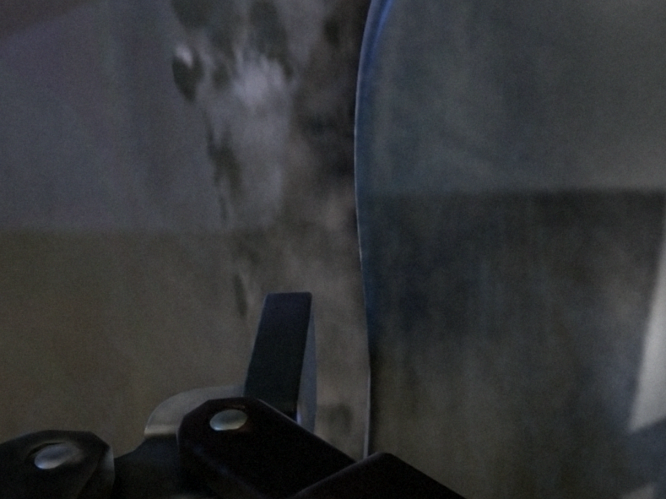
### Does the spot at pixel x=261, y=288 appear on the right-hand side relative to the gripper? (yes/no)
no

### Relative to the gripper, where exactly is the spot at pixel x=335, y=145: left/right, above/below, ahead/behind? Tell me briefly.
4 cm to the left, 3 cm up and 2 cm forward in the hand's frame.

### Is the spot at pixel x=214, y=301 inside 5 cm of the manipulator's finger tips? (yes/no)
no

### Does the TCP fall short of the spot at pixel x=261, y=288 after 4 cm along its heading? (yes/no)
no

